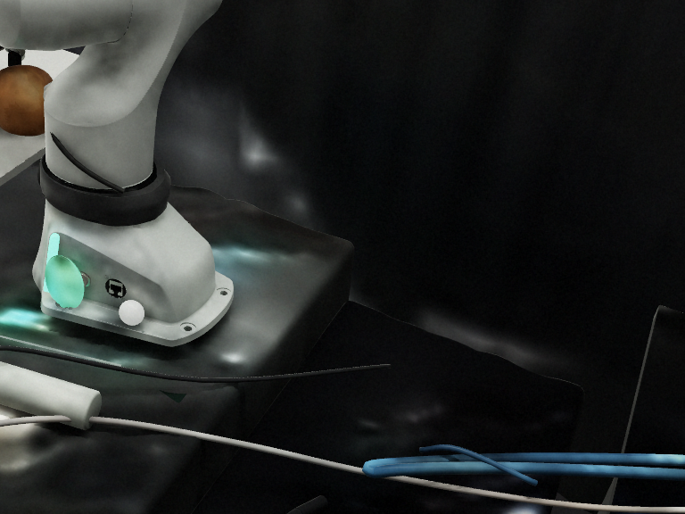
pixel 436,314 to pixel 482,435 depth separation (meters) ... 0.85
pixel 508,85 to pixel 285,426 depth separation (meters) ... 0.60
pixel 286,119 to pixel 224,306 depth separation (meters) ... 0.79
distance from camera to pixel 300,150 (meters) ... 1.87
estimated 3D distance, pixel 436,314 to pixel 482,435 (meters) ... 0.85
